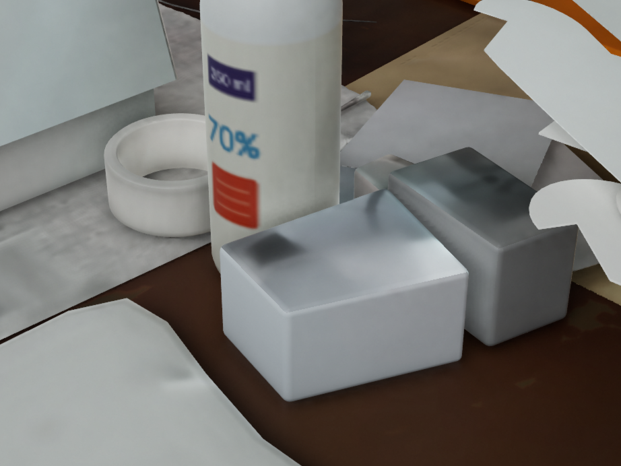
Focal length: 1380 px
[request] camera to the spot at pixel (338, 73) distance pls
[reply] Approx. 21 inches
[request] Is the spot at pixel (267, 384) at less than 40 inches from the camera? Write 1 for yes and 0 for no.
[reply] 1
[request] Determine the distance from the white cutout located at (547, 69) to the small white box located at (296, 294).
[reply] Approx. 5 inches
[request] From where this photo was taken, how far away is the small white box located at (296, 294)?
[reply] Approx. 20 inches
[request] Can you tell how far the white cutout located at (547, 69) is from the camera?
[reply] Approx. 19 inches
